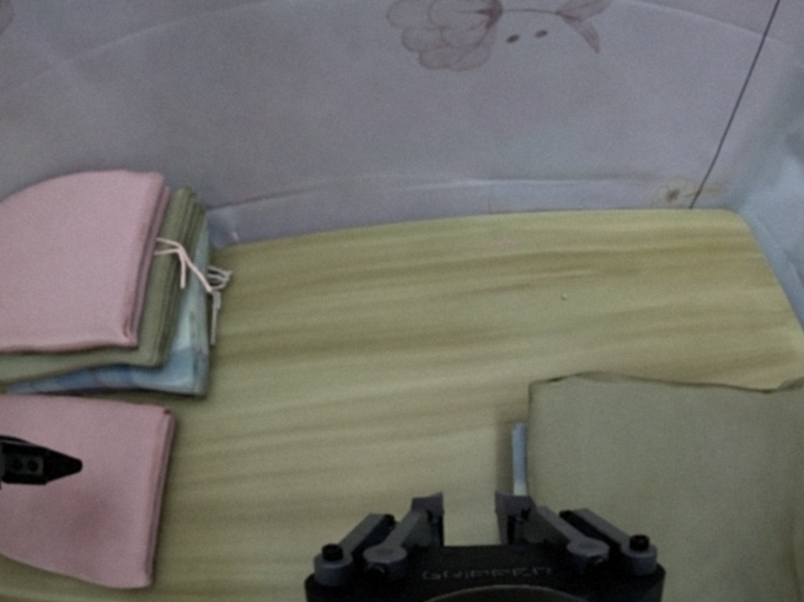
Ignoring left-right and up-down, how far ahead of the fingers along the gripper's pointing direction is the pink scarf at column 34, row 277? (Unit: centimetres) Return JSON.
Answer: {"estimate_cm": 9}
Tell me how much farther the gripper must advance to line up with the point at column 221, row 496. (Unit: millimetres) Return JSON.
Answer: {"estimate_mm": 127}
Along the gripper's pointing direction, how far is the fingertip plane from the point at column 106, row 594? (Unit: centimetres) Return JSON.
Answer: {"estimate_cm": 8}
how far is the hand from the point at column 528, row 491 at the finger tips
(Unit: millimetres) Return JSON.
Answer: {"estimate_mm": 88}
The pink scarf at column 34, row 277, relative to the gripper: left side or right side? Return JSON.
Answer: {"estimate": "left"}
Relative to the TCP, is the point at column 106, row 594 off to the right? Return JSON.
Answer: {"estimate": false}
